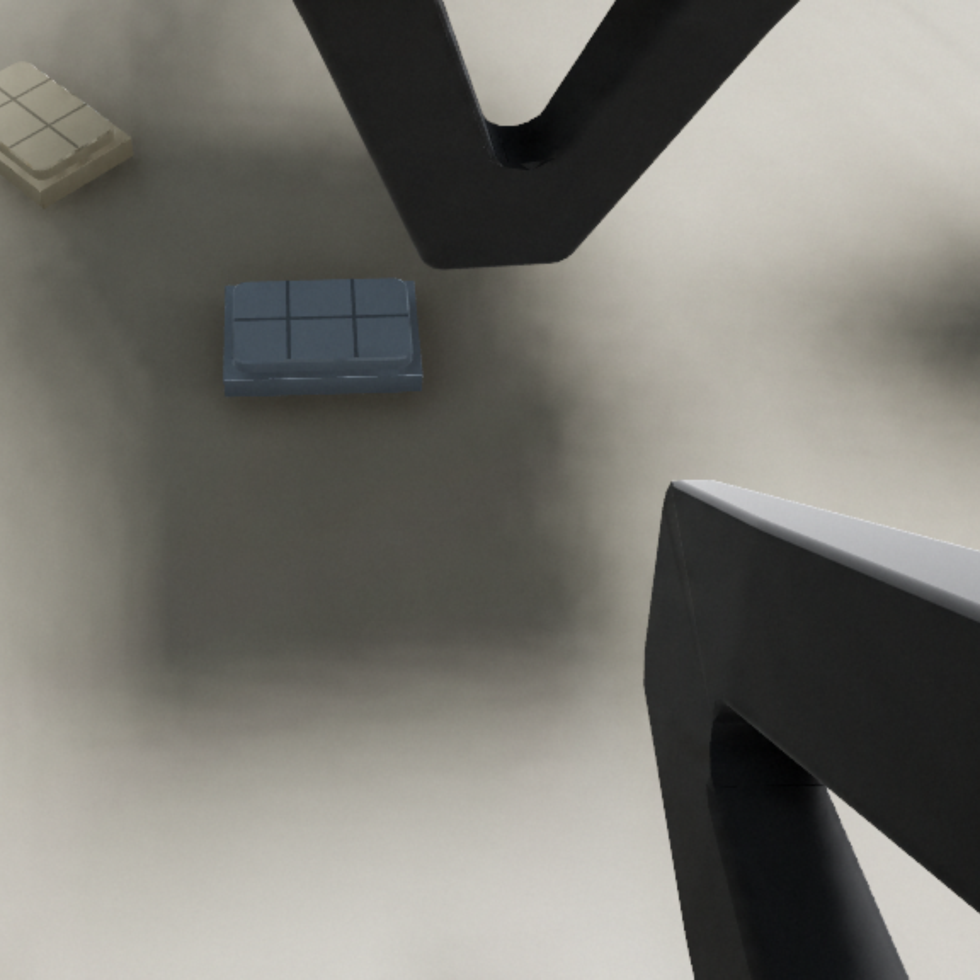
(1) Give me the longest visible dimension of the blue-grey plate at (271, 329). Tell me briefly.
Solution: The object referred to as the blue-grey plate at (271, 329) is roughly 0.9 in long.
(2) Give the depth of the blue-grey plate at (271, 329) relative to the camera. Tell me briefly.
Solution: The blue-grey plate at (271, 329) appears at a camera distance of 6.5 in.
